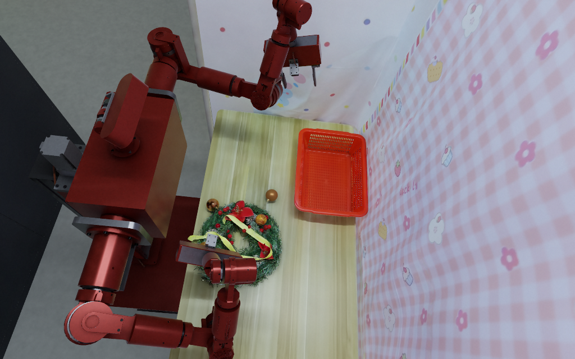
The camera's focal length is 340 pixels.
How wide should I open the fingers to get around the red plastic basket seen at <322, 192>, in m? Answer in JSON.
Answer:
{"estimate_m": 0.3}
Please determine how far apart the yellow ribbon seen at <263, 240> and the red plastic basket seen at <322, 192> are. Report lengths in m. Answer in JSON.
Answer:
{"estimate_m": 0.3}
